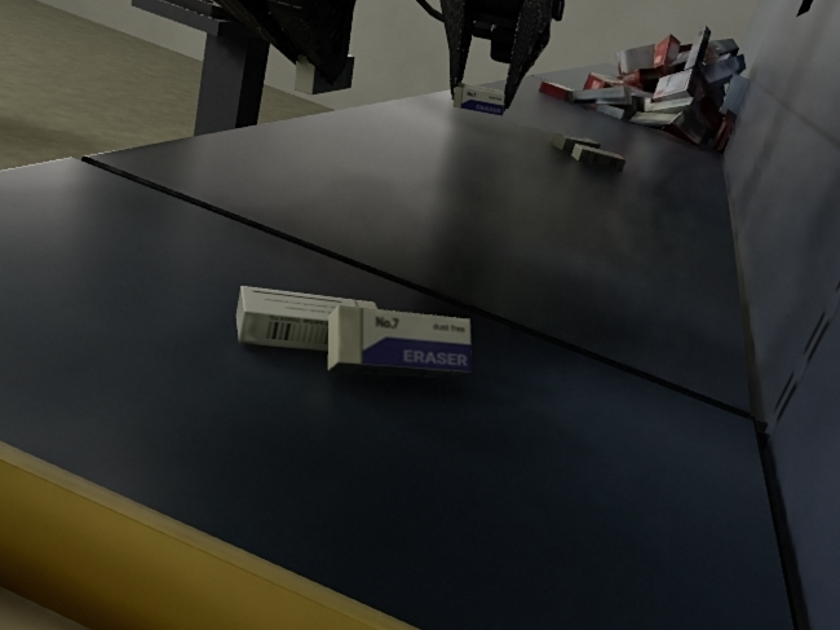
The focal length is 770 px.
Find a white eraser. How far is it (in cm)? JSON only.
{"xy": [424, 348], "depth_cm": 22.9}
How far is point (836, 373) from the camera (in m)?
0.239
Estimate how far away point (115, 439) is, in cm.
17.3
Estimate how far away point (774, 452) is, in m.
0.271
